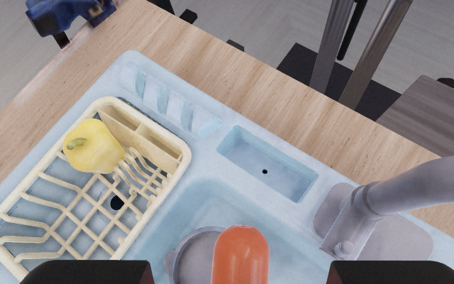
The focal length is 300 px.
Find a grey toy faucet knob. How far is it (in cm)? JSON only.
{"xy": [349, 246], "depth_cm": 17.6}
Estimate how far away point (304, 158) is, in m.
0.284
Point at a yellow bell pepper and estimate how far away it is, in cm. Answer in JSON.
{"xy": [85, 155], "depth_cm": 27.9}
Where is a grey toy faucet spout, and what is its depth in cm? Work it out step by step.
Position in the image: (392, 200)
Endpoints: (402, 172), (410, 210)
Size in pixels = √((410 − 402)² + (210 − 172)²) = 39 px
True size ≈ 2.1 cm
Depth = focal length × true size / size in pixels = 300 × 2.1 / 39 = 16.2 cm
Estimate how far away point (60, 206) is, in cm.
34.1
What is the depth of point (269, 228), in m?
0.304
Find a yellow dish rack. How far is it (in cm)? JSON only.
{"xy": [133, 143], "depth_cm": 32.6}
